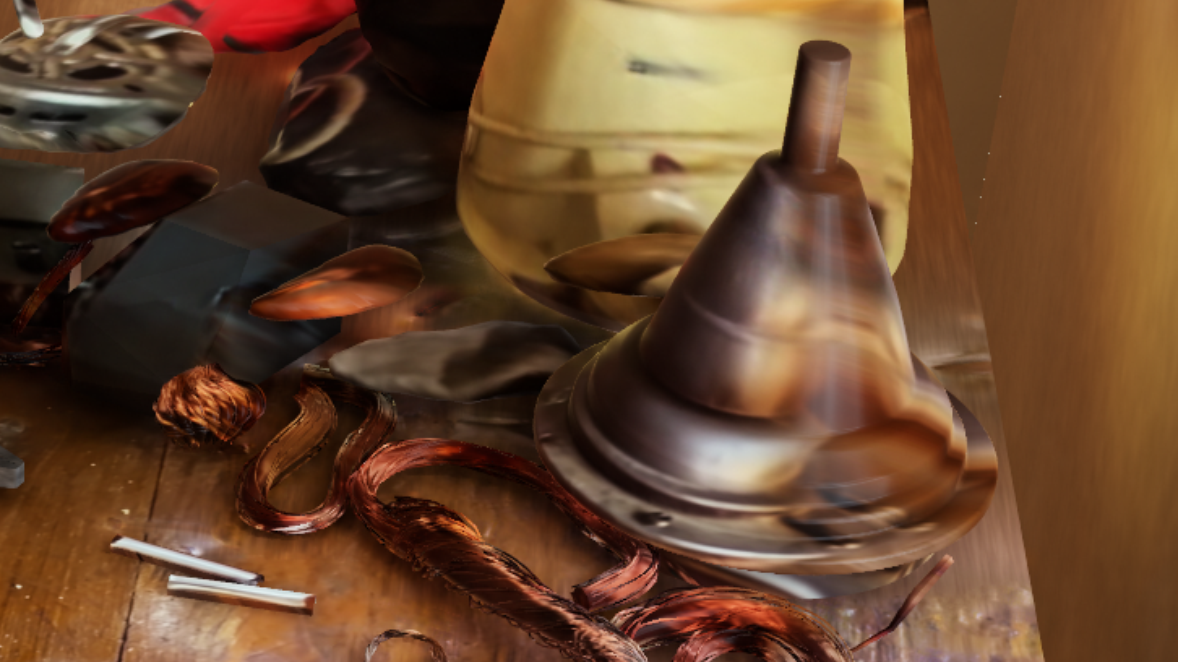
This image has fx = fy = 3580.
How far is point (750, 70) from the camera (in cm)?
161.3
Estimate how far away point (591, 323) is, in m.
1.687
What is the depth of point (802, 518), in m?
1.482
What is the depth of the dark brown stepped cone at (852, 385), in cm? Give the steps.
Actual size: about 16.9 cm
Edges: (686, 259), (994, 492)
Size in pixels = sqrt((994 - 686)^2 + (492 - 259)^2) = 386 px
Depth = focal length * actual size / size in pixels = 3580 * 16.9 / 386 = 156.7 cm
